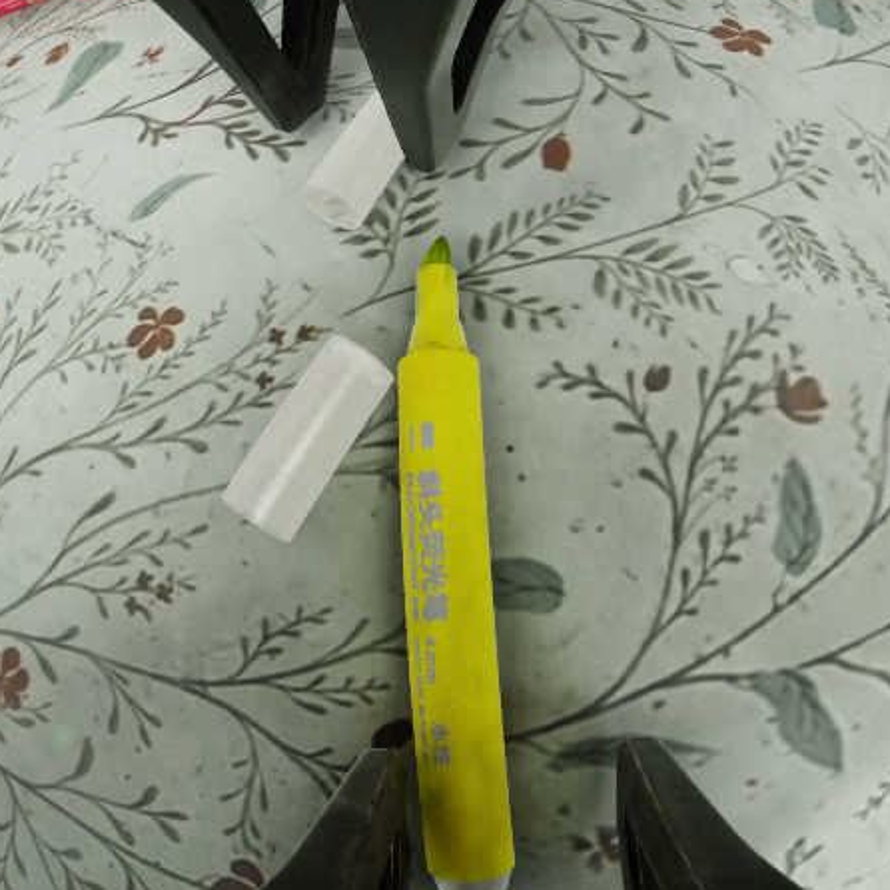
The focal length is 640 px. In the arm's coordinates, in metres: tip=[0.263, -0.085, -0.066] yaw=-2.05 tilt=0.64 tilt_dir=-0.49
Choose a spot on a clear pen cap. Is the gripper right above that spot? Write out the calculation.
Clear pen cap: pixel (326, 430)
Going straight down, the gripper lands at: (510, 759)
Offset right in the image ~ -0.031 m
Offset up in the image ~ 0.059 m
Image right, in the arm's axes = (cos(yaw), sin(yaw)) = (cos(-2.05), sin(-2.05)) = (-0.461, -0.887)
Image up, in the arm's axes = (-sin(yaw), cos(yaw)) = (0.887, -0.461)
Move = offset right * image right + offset up * image up = -0.031 * (-0.461, -0.887) + 0.059 * (0.887, -0.461) = (0.067, 0.000) m
Target = tip + move = (0.263, -0.085) + (0.067, 0.000) = (0.330, -0.085) m
Length of the move = sqrt(0.067**2 + 0.000**2) = 0.067 m
Lined up (within 0.02 m)? 0.067 >= 0.02, so no
